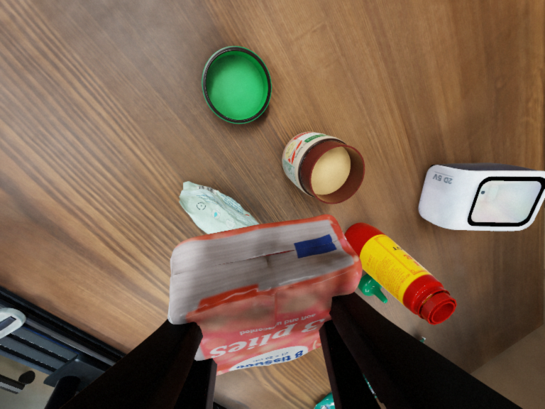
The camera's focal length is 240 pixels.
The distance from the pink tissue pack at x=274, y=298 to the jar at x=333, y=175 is 20.8 cm.
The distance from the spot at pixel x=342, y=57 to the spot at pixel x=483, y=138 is 27.5 cm.
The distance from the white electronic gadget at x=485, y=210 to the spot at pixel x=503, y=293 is 38.8 cm.
